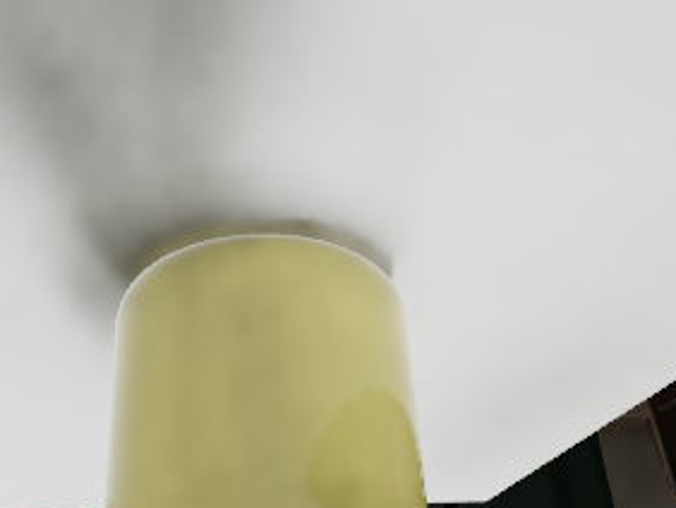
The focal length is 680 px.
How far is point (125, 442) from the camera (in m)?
0.170
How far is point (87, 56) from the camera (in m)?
0.131
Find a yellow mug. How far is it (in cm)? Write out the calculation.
Location: (269, 339)
Edges: (110, 412), (416, 410)
Size in pixels = √((416 − 110)² + (412 − 410)²) = 306 px
Actual size ≈ 8.0 cm
Distance from the camera = focal length × actual size / size in pixels = 680 × 8.0 / 306 = 17.8 cm
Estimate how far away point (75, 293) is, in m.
0.224
